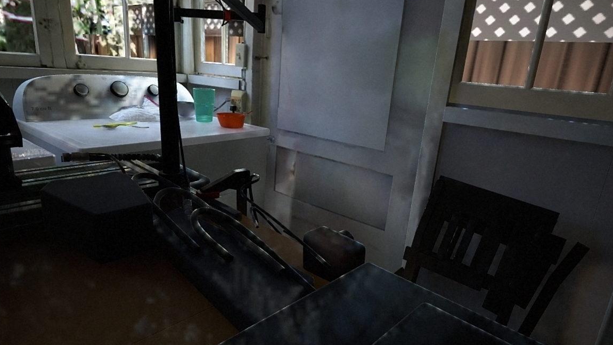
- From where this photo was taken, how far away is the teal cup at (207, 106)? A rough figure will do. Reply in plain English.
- That's 158 cm.
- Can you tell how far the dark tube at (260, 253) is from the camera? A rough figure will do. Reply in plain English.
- Around 45 cm.
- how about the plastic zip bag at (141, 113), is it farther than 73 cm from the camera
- Yes.
